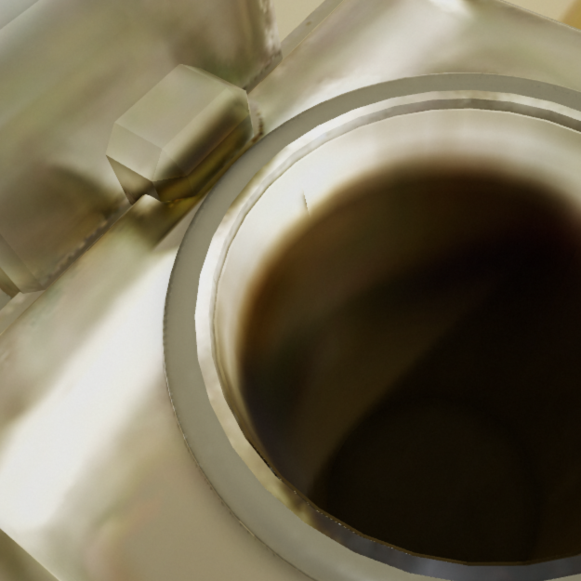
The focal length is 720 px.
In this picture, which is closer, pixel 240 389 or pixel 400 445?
pixel 240 389

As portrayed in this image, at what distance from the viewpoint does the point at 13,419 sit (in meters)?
0.079

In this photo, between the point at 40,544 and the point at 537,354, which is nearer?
the point at 40,544

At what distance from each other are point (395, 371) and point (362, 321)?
25 millimetres

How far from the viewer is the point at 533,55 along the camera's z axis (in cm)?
9.8

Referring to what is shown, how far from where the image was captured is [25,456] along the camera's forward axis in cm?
7.7

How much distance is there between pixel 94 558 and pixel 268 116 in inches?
2.29

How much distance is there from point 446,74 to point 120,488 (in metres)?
0.065

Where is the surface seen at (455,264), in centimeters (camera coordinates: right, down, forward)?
(2.8, -0.4, 12.1)

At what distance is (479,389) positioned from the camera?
0.497 feet

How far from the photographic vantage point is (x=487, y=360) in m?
0.141

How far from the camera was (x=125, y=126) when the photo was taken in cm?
9.0

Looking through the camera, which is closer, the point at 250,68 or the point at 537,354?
the point at 250,68

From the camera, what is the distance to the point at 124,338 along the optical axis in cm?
8.3

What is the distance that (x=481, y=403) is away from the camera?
0.155 metres

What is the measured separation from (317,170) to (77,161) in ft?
0.098

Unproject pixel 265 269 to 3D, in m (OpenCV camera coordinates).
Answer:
(-0.003, -0.003, 0.097)
